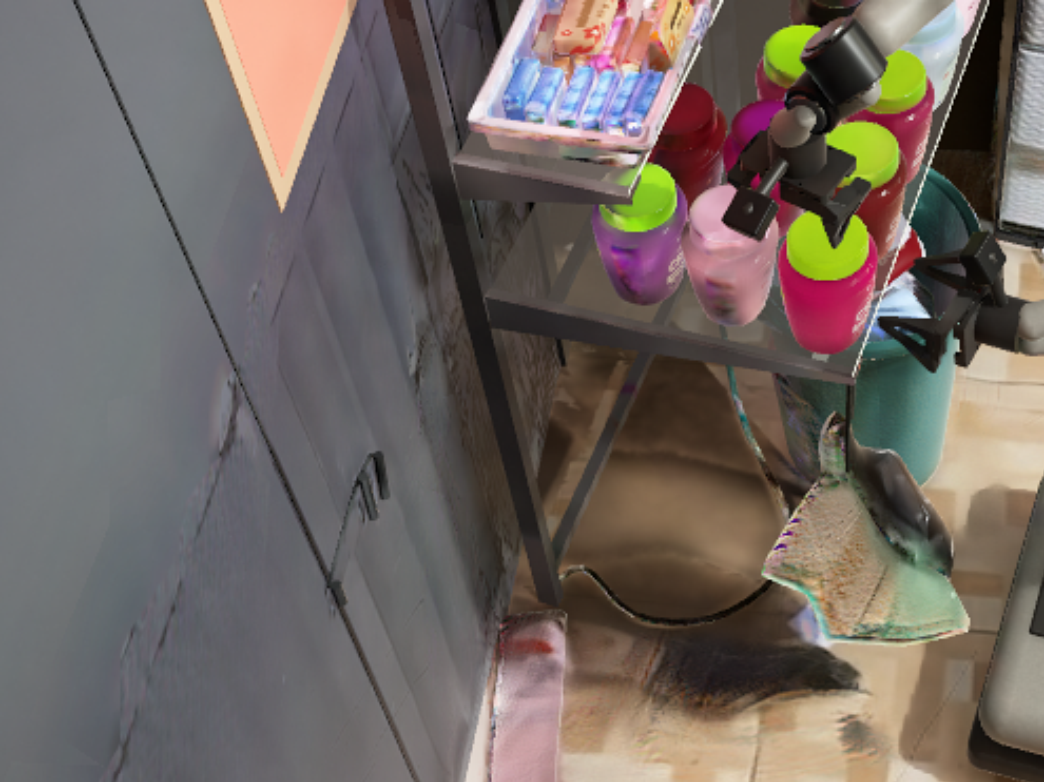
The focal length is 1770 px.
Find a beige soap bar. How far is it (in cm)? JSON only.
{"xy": [576, 26], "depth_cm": 190.2}
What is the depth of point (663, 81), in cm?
188.3
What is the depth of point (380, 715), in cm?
205.7
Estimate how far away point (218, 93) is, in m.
1.48
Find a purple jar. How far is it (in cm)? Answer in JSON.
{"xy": [635, 275], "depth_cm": 200.2}
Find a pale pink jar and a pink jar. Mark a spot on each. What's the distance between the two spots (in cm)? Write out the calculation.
Pale pink jar: pixel (718, 285), depth ≈ 194.6 cm
Pink jar: pixel (832, 304), depth ≈ 190.4 cm
Offset in the image plane ≈ 12.3 cm
Depth offset = 194.6 − 190.4 = 4.2 cm
Distance = √(offset in the image plane² + depth offset²) = √(12.3² + 4.2²) = 13.0 cm
